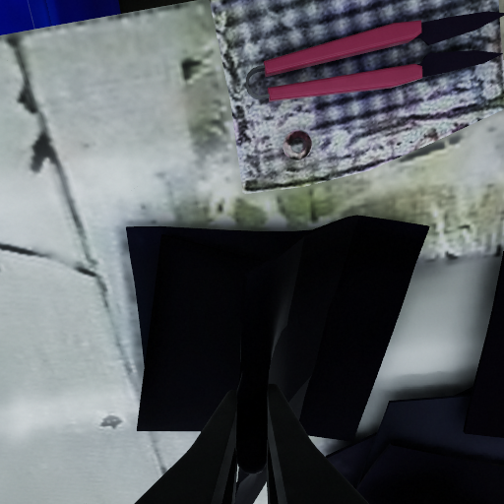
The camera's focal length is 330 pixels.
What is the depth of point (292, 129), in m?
0.150
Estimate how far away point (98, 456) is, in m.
0.219
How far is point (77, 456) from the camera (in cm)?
21.9
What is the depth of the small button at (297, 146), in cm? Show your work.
True span ≈ 1.3 cm
Opposite edges: (297, 129), (297, 160)
Apparent span = 160 - 129 = 31 px
Depth = focal length · true span / apparent span = 330 · 1.3 / 31 = 13.8 cm
